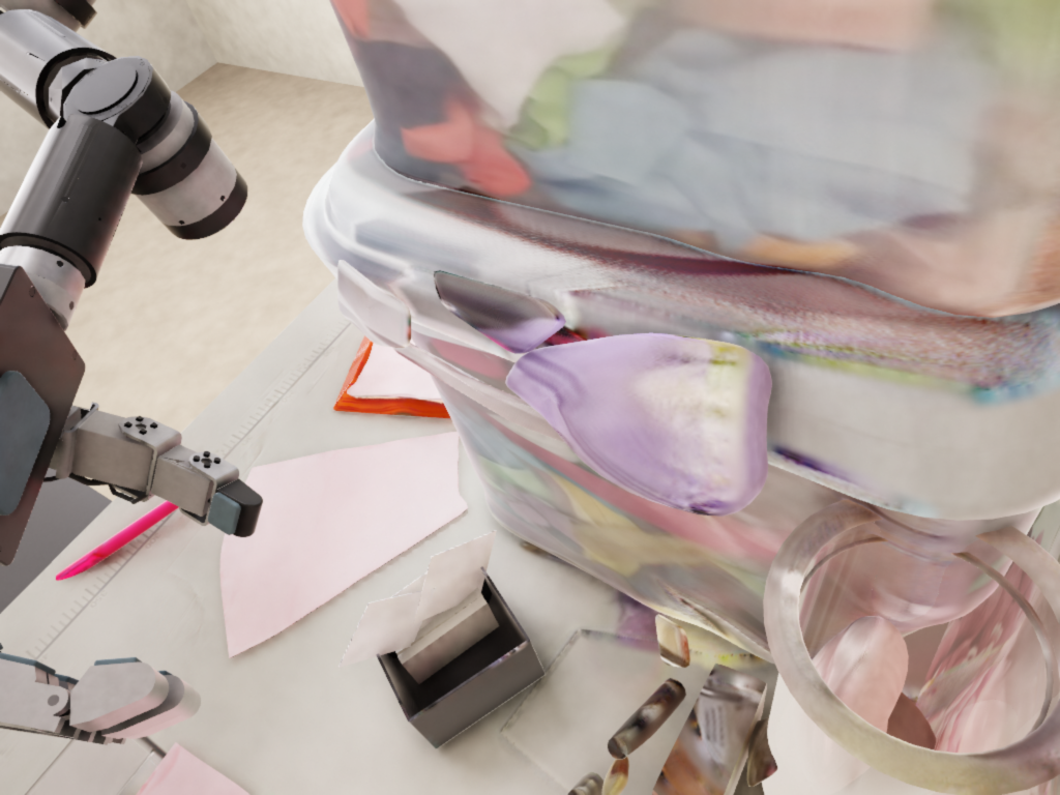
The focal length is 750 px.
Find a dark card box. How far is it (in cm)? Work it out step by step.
Pixel: (469, 688)
Edges: (397, 700), (516, 618)
Span in the image = sqrt((516 - 397)^2 + (700 - 618)^2) = 145 px
Actual span ≈ 7.9 cm
Depth = focal length * actual span / span in the image = 750 * 7.9 / 145 = 40.9 cm
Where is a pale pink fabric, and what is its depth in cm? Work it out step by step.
Pixel: (311, 504)
Edges: (220, 580), (447, 432)
Span in the image = sqrt((447 - 220)^2 + (580 - 432)^2) = 271 px
Actual span ≈ 19.0 cm
Depth = focal length * actual span / span in the image = 750 * 19.0 / 271 = 52.6 cm
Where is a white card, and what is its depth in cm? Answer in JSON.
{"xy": [451, 569], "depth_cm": 41.8}
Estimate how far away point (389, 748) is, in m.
0.436
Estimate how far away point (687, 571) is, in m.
0.388
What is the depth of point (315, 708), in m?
0.459
